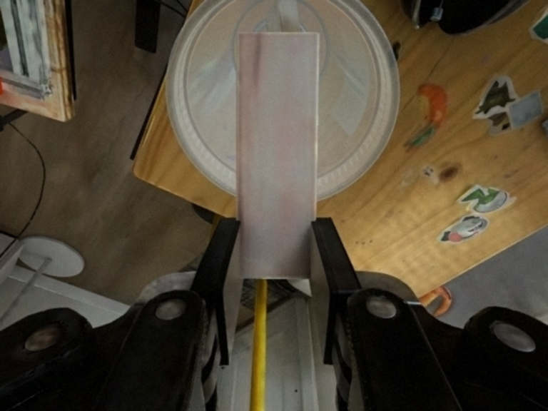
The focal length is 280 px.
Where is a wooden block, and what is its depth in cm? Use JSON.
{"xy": [268, 92], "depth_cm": 8.4}
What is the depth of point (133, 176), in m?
1.46
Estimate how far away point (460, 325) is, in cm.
100.7
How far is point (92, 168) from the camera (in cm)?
143.2
